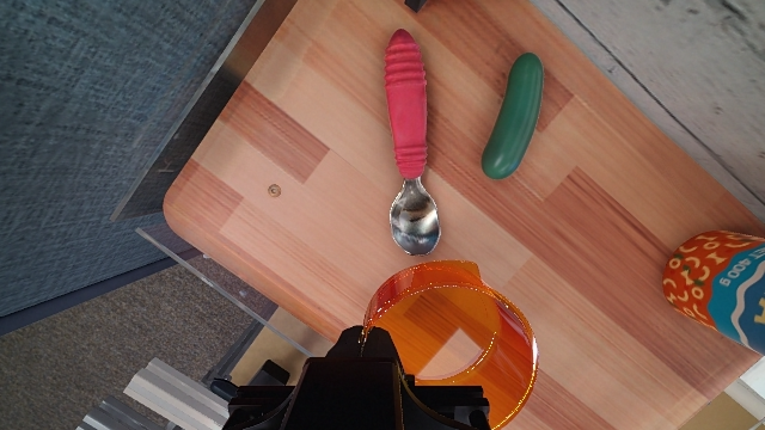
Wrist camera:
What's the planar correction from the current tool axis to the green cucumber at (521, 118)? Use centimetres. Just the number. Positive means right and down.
8.6, -11.8

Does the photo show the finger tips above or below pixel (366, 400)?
Above

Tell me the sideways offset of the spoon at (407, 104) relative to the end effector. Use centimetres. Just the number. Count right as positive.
2.3

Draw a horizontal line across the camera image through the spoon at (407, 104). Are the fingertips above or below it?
Below

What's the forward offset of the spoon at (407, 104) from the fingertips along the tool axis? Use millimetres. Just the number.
26

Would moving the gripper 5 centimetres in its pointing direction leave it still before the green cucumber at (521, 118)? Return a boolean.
False

